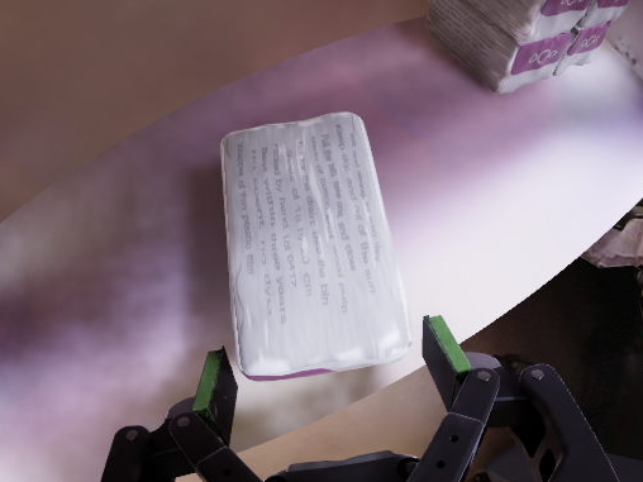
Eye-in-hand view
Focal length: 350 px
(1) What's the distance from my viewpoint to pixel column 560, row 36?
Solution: Roughly 19 centimetres
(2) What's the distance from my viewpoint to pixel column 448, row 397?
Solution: Roughly 12 centimetres
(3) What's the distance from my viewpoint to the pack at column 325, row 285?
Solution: Roughly 12 centimetres
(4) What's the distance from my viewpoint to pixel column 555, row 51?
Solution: Roughly 20 centimetres
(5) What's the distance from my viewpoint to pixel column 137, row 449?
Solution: Roughly 9 centimetres
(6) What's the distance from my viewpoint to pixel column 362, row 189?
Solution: Roughly 13 centimetres
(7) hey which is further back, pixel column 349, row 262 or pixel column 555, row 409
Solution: Pixel column 349, row 262
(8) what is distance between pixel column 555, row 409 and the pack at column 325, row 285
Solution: Roughly 8 centimetres
